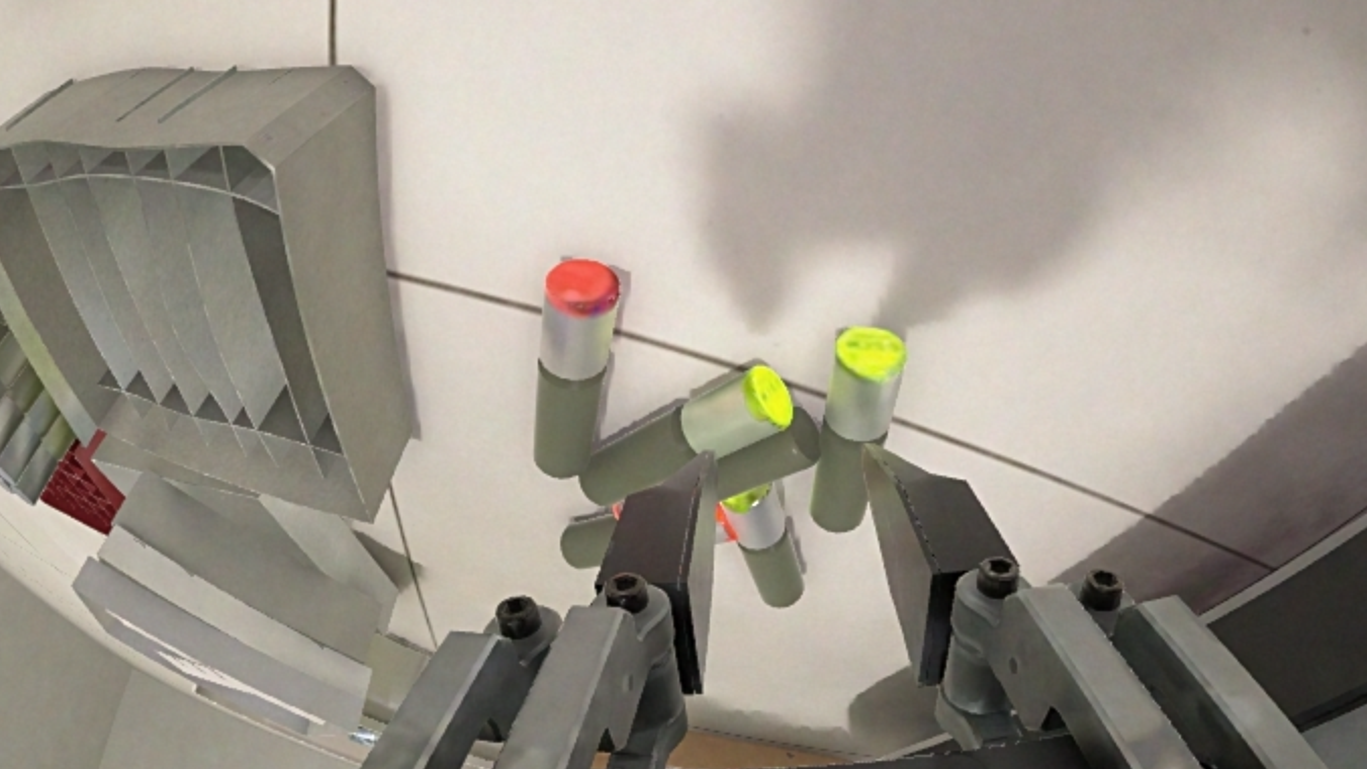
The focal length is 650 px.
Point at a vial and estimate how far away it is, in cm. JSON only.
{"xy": [866, 377], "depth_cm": 15.9}
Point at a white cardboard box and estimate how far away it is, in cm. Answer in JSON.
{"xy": [110, 585], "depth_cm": 20.0}
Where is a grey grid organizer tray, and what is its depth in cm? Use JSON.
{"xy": [130, 235], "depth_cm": 12.7}
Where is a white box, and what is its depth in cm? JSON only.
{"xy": [150, 519], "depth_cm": 22.3}
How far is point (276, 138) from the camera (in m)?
0.095
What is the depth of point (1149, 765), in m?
0.038
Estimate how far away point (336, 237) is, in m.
0.131
